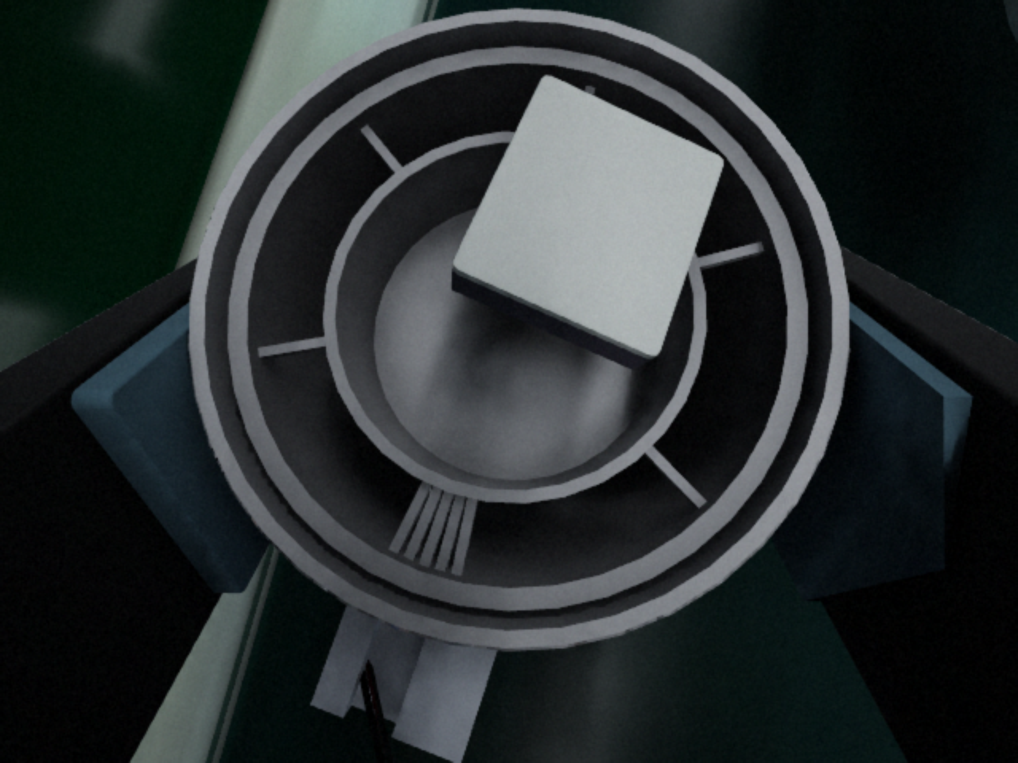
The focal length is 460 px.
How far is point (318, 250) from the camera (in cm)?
5.6
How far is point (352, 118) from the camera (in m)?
0.048
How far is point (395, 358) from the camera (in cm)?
5.7
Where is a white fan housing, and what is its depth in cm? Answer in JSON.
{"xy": [497, 426], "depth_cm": 5.6}
